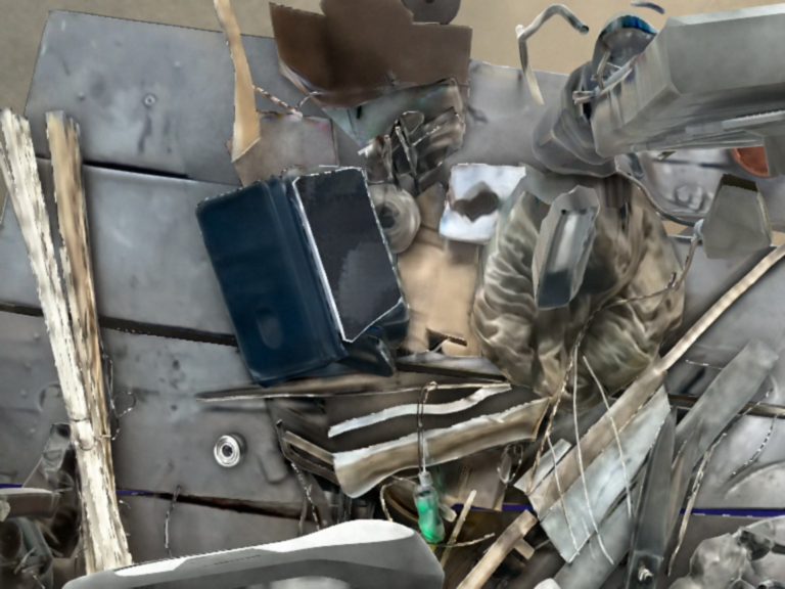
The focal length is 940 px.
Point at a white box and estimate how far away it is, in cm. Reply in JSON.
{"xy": [468, 220], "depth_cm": 88.5}
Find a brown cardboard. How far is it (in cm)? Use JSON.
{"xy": [364, 72], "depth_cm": 89.3}
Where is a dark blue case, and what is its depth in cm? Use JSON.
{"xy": [291, 265], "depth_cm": 85.7}
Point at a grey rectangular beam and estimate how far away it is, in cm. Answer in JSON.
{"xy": [728, 78], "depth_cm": 33.4}
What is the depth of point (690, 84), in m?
0.335
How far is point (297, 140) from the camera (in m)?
0.885
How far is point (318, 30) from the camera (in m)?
0.877
